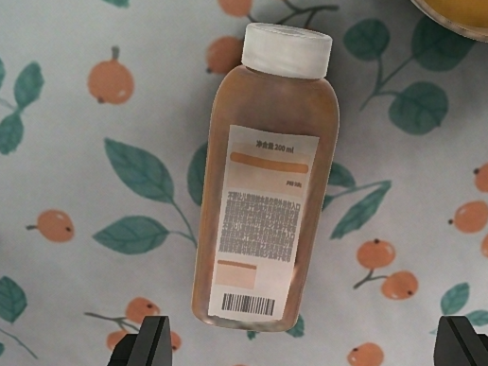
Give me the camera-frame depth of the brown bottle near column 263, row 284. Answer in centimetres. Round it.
25cm
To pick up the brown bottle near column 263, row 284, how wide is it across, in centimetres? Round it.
6cm
